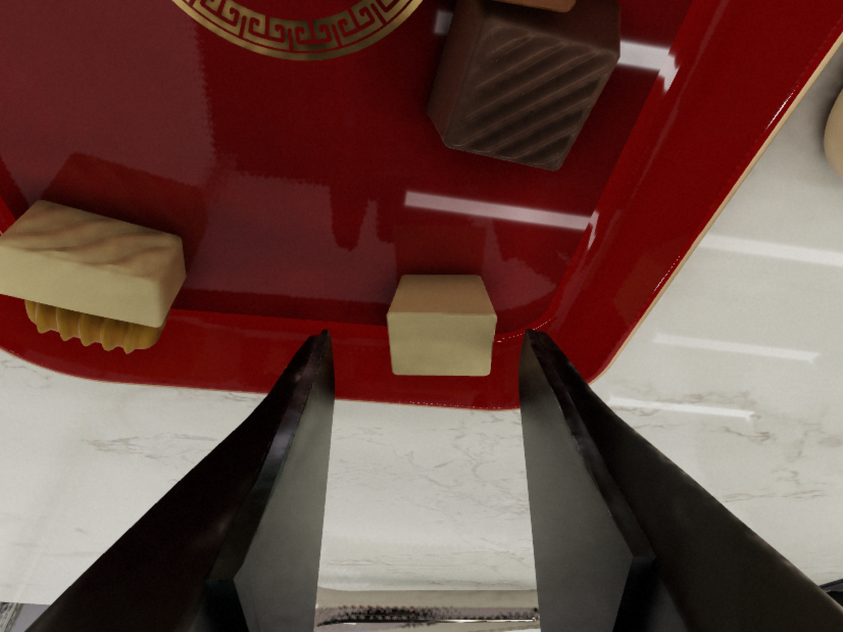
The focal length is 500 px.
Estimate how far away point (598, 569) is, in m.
0.078
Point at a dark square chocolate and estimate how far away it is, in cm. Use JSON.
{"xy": [549, 74], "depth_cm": 7.7}
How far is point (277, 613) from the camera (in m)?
0.081
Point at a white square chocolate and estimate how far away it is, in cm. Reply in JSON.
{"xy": [438, 321], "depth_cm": 12.3}
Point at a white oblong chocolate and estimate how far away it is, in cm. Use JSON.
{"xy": [103, 247], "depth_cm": 11.4}
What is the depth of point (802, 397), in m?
0.181
